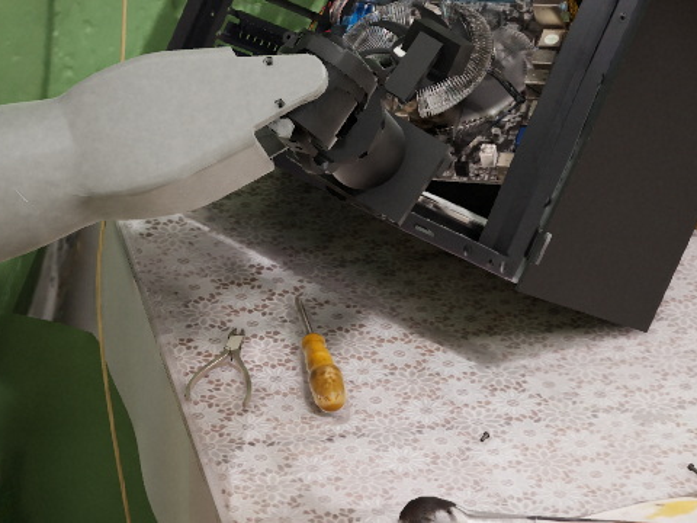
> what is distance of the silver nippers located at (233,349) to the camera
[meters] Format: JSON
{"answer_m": 2.6}
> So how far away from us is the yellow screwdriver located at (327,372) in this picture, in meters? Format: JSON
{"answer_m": 2.5}
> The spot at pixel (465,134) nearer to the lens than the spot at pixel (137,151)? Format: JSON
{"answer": false}
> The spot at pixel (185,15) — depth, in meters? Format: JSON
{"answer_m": 2.7}
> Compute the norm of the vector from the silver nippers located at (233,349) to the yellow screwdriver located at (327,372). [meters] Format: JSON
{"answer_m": 0.1}
